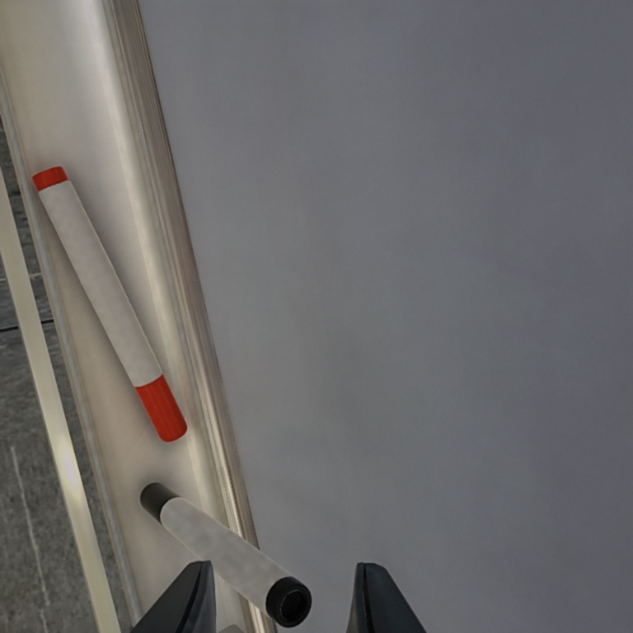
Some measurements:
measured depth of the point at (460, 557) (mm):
132
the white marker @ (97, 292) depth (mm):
205
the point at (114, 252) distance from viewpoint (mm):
219
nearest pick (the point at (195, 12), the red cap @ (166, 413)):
point at (195, 12)
